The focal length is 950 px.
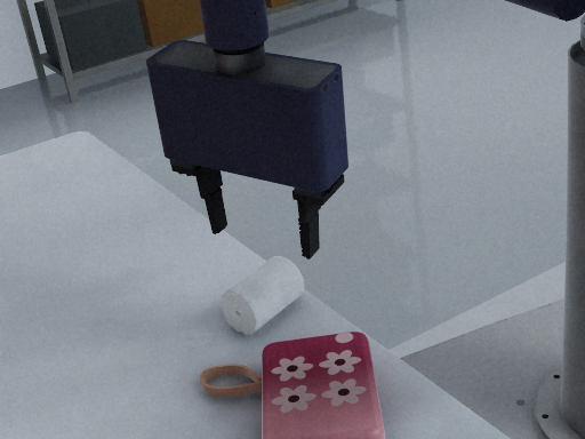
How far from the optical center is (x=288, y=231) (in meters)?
2.502

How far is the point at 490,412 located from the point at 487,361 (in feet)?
0.371

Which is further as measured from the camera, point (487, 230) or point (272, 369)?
point (487, 230)

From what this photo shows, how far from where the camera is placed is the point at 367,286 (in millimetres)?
2207

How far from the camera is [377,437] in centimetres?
64.7

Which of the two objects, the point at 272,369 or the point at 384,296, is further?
the point at 384,296

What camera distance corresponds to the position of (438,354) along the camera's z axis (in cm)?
141.2

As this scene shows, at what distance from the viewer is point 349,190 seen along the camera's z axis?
105.18 inches

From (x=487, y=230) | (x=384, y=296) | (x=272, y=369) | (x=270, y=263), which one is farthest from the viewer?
(x=487, y=230)

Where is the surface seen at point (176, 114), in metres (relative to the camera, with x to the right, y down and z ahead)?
(-0.089, -0.080, 0.725)

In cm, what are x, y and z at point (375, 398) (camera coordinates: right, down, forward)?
(5.9, 12.8, 67.8)

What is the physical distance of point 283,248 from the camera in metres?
2.422

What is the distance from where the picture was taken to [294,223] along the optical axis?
253.8 cm

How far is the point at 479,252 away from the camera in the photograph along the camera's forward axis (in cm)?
227.5

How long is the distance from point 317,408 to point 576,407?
2.057ft

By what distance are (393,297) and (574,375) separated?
977 mm

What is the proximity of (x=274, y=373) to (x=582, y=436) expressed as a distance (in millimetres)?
631
